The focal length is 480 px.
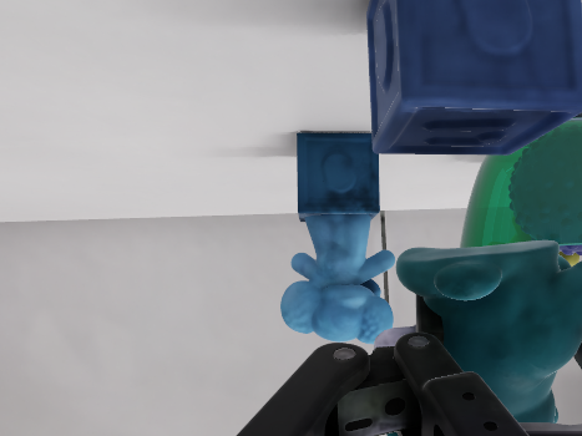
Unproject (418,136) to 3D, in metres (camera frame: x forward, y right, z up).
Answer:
(0.153, 0.043, 0.027)

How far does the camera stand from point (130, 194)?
0.566 meters

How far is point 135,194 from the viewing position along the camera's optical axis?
1.856 feet

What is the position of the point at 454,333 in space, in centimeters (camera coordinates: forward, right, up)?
(12.6, 4.7, -3.3)

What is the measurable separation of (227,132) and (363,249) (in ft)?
0.386

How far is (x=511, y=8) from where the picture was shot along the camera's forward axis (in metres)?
0.121

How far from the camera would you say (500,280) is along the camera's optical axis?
117mm

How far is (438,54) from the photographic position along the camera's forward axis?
0.122 metres

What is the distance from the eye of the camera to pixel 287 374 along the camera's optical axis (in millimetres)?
692

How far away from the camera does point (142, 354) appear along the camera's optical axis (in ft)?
2.379

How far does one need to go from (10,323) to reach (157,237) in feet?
0.719

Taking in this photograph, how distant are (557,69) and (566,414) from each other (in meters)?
0.692

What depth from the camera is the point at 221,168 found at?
0.440 meters

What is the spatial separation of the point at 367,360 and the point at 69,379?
0.718 meters
